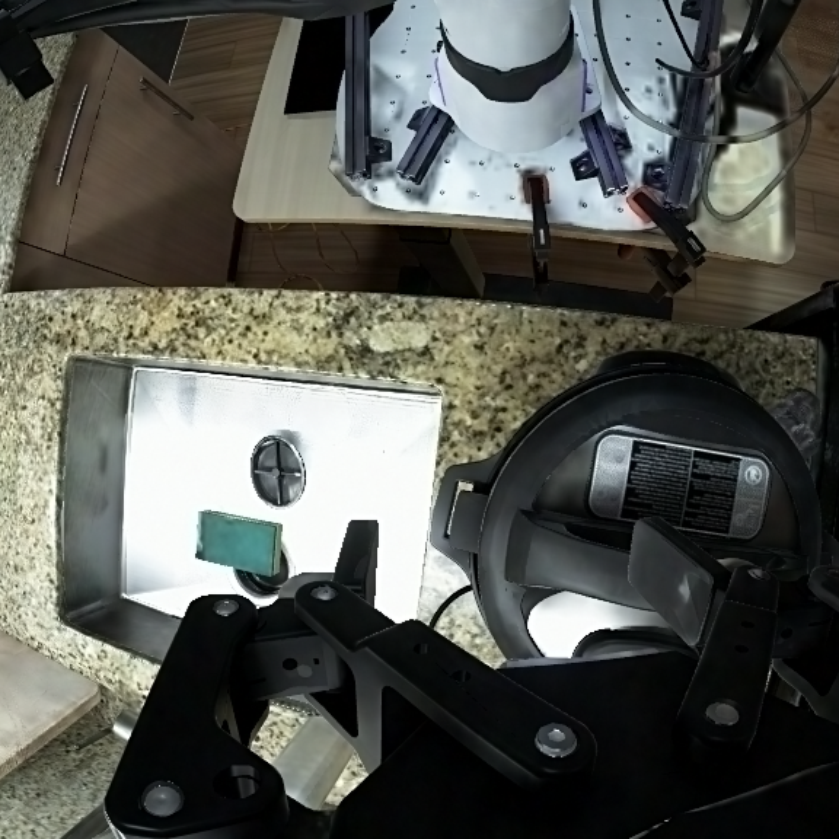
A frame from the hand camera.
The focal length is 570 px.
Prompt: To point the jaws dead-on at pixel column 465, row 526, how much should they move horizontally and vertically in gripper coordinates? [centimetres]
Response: Shift 1.2 cm right and 7.3 cm down.

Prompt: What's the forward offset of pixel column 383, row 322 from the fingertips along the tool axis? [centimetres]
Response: 42.7 cm.

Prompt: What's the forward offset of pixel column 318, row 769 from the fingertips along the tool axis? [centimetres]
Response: 22.9 cm.

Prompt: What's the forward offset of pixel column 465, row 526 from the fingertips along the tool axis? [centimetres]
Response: 17.2 cm.

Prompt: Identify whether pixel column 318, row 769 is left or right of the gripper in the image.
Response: It's left for pixel column 318, row 769.

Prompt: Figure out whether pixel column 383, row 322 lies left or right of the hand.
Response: I'd say left.

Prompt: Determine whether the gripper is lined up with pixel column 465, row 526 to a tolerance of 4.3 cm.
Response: No.

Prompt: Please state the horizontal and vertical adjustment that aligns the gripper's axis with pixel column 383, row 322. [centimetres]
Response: You'd move 4.3 cm left and 3.7 cm up.

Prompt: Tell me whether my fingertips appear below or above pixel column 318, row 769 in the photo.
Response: The fingertips appear above pixel column 318, row 769 in the photo.

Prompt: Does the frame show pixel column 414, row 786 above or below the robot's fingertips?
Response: In the frame, pixel column 414, row 786 is below the robot's fingertips.

